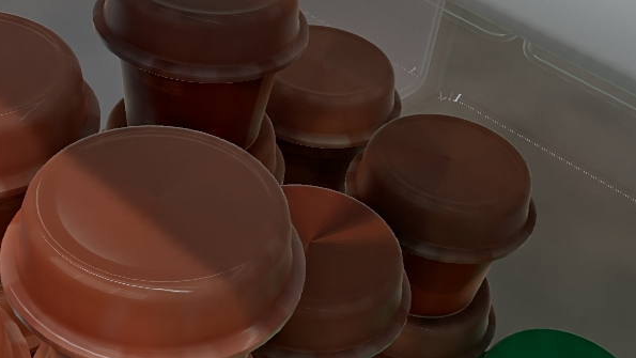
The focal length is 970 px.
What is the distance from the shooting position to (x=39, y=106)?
0.201m

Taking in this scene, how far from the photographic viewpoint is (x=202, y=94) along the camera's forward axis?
25.5 centimetres

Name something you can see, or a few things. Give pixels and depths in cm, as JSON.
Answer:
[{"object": "brown jelly cup", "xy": [165, 207], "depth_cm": 18.1}]

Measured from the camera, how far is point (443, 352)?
1.021 feet

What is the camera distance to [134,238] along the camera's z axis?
173 mm

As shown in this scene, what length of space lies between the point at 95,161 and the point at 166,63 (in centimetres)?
6.1

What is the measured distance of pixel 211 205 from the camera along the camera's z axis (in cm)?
18.4

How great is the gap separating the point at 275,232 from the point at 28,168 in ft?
0.195

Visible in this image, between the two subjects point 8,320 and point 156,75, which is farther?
point 156,75

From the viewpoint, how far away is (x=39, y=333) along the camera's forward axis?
0.561 feet

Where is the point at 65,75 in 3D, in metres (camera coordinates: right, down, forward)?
(-0.055, -0.023, 0.210)

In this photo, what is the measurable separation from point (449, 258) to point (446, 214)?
13mm

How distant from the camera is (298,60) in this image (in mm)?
326

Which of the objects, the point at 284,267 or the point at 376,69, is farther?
the point at 376,69

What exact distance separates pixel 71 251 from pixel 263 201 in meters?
0.039

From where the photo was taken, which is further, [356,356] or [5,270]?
[356,356]

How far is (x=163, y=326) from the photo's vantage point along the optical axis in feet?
0.549

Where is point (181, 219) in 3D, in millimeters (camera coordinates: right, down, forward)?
(-25, 8, 179)
